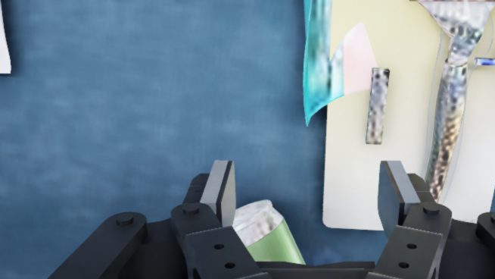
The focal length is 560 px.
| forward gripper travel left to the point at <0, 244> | 90 millimetres |
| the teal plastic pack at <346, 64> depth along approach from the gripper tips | 85 millimetres |
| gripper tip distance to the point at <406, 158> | 106 millimetres |
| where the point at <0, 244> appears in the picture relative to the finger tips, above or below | below |
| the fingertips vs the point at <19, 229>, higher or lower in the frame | higher |
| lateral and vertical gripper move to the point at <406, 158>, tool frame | 56 millimetres right; 25 millimetres down |
